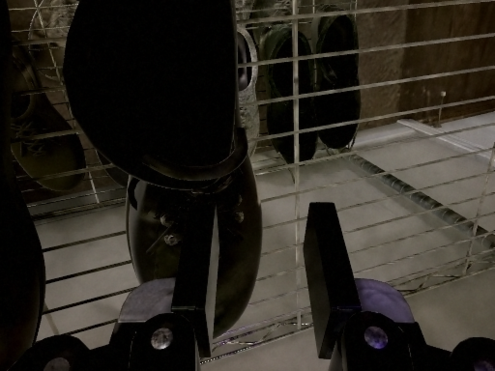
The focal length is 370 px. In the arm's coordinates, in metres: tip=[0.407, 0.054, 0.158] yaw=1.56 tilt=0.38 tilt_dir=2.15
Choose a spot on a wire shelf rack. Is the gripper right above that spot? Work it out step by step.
Wire shelf rack: at (475, 229)
Where the gripper would land: (183, 112)
Gap right in the picture ≈ 0.355 m
Gap up in the picture ≈ -0.185 m
Picture right, in the arm's axes = (cos(yaw), sin(yaw)) = (cos(1.56), sin(1.56)) = (0.011, 1.000)
Picture up, in the arm's axes = (-sin(yaw), cos(yaw)) = (-1.000, 0.011)
Move = gap right * picture right + gap up * picture up = 0.355 * (0.011, 1.000) + (-0.185) * (-1.000, 0.011) = (0.189, 0.353) m
Target = tip + move = (0.407, 0.054) + (0.189, 0.353) = (0.596, 0.407) m
Distance to move = sqrt(0.189^2 + 0.353^2) = 0.400 m
Lined up (within 0.02 m)? 0.400 >= 0.02, so no
